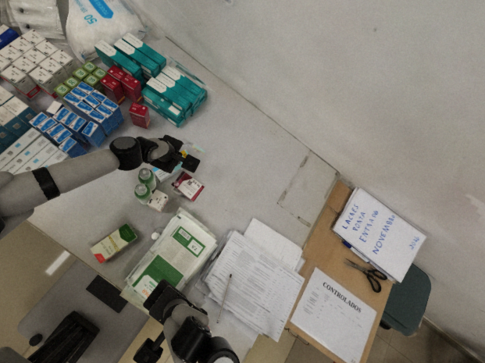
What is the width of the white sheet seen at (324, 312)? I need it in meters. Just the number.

0.297

